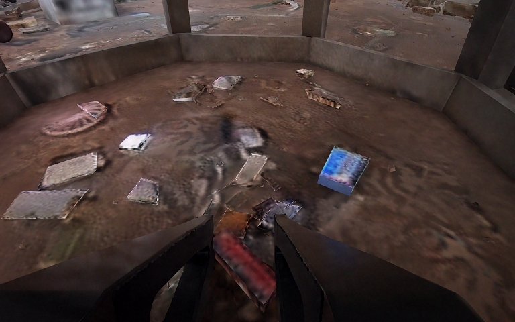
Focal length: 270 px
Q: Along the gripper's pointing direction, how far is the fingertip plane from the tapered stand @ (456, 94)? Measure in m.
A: 0.153 meters
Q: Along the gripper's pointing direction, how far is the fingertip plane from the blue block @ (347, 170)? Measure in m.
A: 0.067 meters
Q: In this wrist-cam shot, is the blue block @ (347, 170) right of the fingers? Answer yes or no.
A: yes
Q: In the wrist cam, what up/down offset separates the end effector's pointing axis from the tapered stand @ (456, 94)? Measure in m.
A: 0.044 meters up
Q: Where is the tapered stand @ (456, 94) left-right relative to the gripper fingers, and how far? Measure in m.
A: 0.187 meters right
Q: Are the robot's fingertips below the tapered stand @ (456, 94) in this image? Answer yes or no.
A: yes
